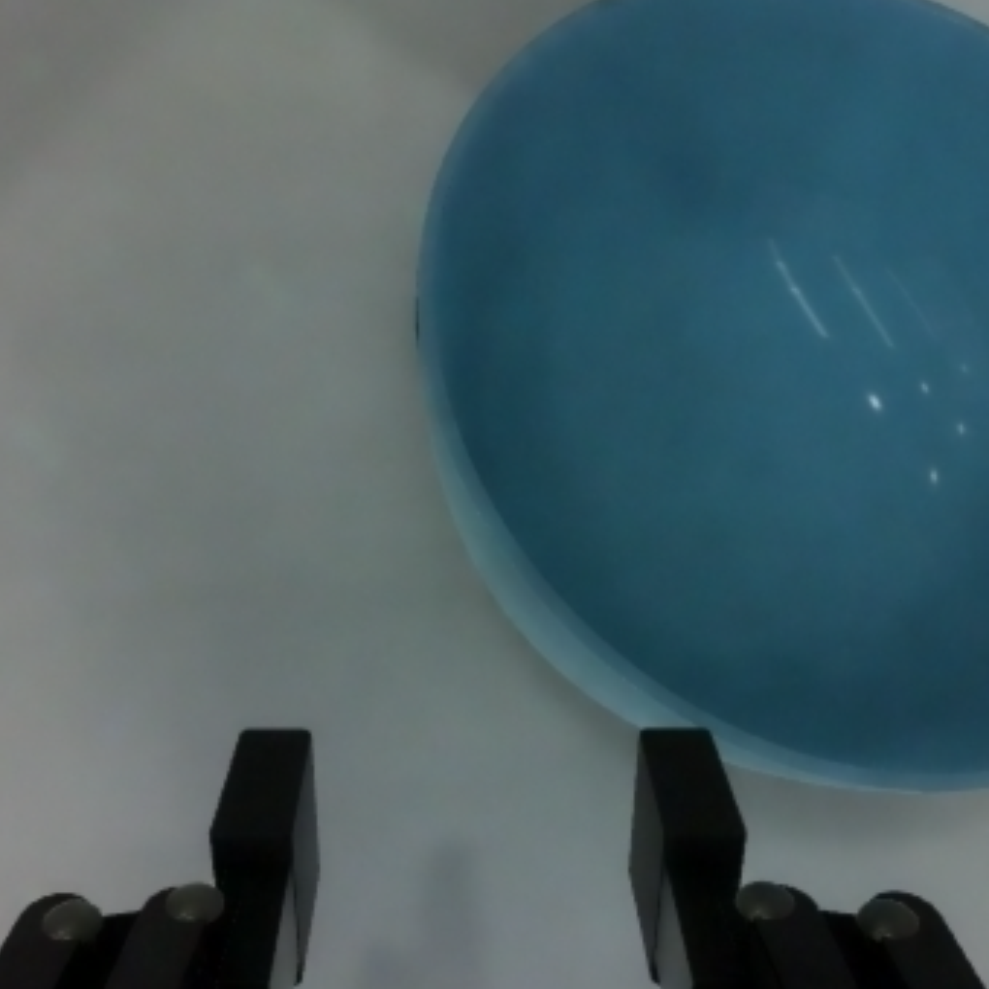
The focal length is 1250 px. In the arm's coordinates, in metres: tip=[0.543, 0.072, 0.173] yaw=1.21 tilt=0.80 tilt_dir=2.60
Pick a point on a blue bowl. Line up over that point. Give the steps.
Blue bowl: pixel (702, 333)
Going straight down, the gripper lands at: (357, 891)
Gap right in the image ≈ 0.074 m
Gap up in the image ≈ 0.121 m
Image right, in the arm's axes = (cos(yaw), sin(yaw)) = (cos(1.21), sin(1.21)) = (0.353, 0.936)
Image up, in the arm's axes = (-sin(yaw), cos(yaw)) = (-0.936, 0.353)
Move = gap right × image right + gap up × image up = 0.074 × (0.353, 0.936) + 0.121 × (-0.936, 0.353) = (-0.087, 0.112) m
Goal = tip + move = (0.543, 0.072) + (-0.087, 0.112) = (0.456, 0.184) m
Distance to move = √((-0.087)² + 0.112²) = 0.142 m
Lined up before the move (within 0.02 m)? 0.142 ≥ 0.02, so no
